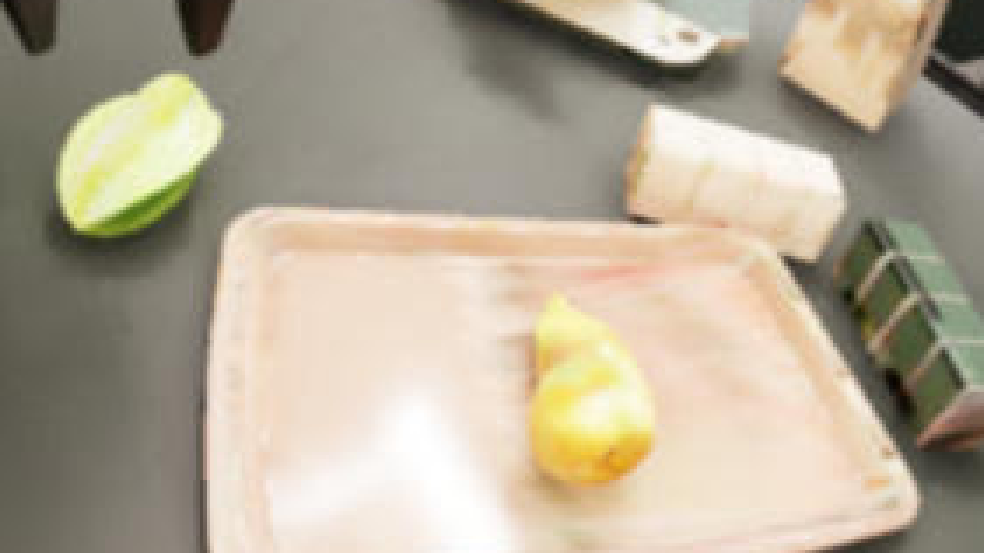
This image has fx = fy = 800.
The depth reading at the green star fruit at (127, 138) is 0.24 m.
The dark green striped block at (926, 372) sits 0.28 m from the camera.
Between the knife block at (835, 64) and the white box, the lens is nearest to the white box.
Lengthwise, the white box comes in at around 0.10 m.
